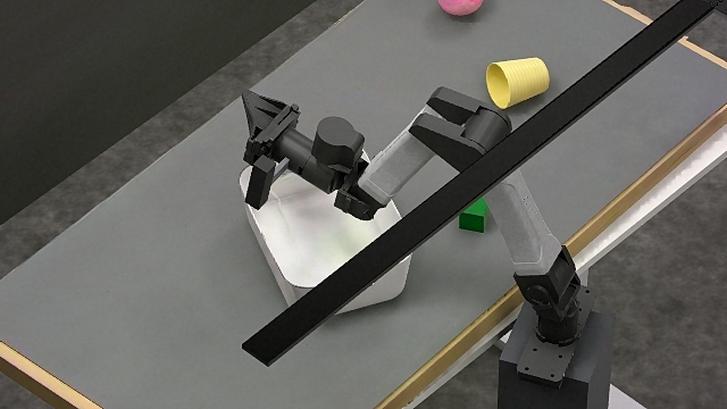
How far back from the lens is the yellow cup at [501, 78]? I'd say 4.68 m.
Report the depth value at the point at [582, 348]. Depth: 4.30 m.
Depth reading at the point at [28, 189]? I'd estimate 5.57 m.
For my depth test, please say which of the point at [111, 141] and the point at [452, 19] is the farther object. It would be the point at [111, 141].
